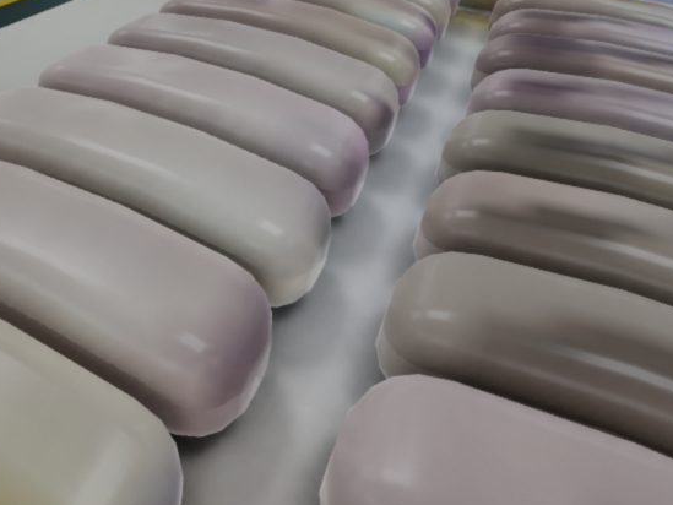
1. Where along the depth axis is the spot at <70, 38>, counting from the camera?
Options: 21.5 cm | 32.0 cm
21.5 cm
2. Please tell me the depth of the spot at <373, 498> as seen from the camera.
Options: 4.0 cm | 8.6 cm | 18.7 cm
8.6 cm
3. From the camera's point of view, is the spot at <349, 17> more than 43 cm away?
Options: Yes | No
No
4. Tell me the distance from the camera to the spot at <330, 90>.
Options: 16.8 cm | 29.8 cm | 9.5 cm | 52.7 cm
16.8 cm
5. Of the spot at <400, 396> and the spot at <244, 43>, which one is farther from the camera?
Options: the spot at <400, 396> | the spot at <244, 43>
the spot at <244, 43>
6. Tell me how far into the scene the spot at <286, 77> sits, measured from the camera.
Options: 35.8 cm | 160.5 cm | 16.9 cm | 75.8 cm
16.9 cm
7. how far is it the spot at <400, 396> to the spot at <286, 77>
Options: 22.7 cm | 15.3 cm | 10.3 cm
10.3 cm
